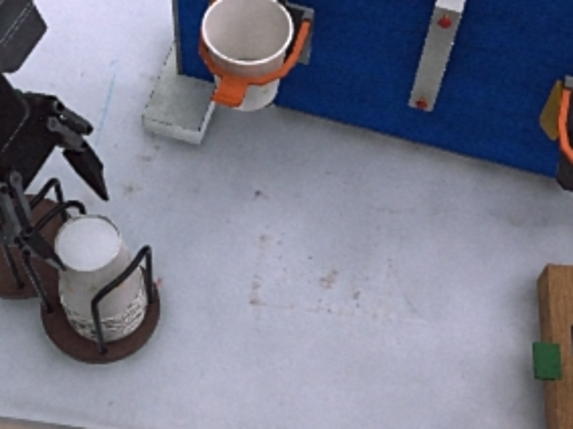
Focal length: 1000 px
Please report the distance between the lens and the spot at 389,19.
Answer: 87.9 cm.
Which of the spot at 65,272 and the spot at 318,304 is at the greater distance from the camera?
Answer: The spot at 318,304.
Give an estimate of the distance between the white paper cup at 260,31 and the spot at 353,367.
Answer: 31.3 cm.
